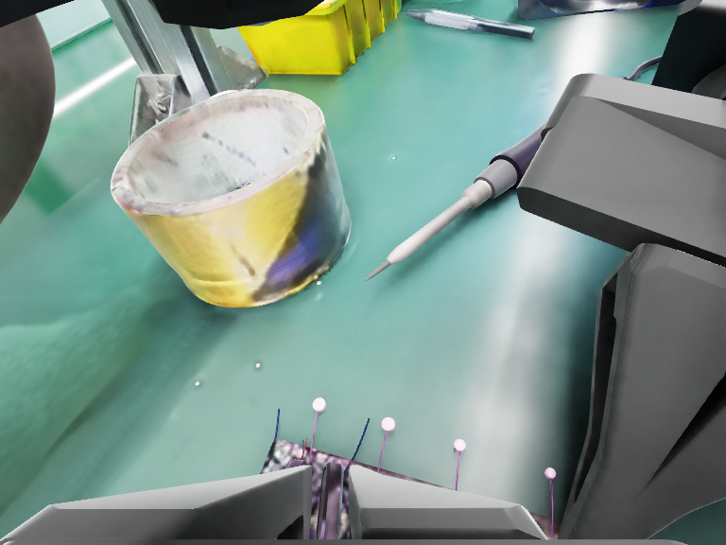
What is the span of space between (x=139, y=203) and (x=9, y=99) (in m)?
0.056

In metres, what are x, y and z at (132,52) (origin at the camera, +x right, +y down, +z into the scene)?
(-0.160, -0.153, 0.273)

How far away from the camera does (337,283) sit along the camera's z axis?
0.179 meters

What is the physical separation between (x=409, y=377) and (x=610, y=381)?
0.071 metres

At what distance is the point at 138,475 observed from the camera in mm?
137

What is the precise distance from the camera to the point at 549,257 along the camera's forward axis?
16.8 cm

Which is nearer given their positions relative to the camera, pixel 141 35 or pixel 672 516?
pixel 672 516

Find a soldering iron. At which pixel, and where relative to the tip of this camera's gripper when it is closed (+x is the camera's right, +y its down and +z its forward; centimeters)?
(510,164), offset (7.9, -11.2, 7.6)

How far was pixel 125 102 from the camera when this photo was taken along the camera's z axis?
0.365 metres

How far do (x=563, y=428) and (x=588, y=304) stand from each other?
5.1cm

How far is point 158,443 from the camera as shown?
144 mm

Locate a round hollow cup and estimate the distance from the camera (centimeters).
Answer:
(203, 207), 13.5 centimeters

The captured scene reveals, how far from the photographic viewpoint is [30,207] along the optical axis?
271mm

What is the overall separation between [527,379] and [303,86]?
0.931 feet

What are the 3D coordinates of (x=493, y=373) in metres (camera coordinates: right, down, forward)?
(0.047, 0.036, 0.140)

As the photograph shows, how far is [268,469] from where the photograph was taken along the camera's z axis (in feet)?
0.423

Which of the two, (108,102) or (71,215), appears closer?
(71,215)

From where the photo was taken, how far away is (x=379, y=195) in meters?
0.214

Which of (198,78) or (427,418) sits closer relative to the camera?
(427,418)
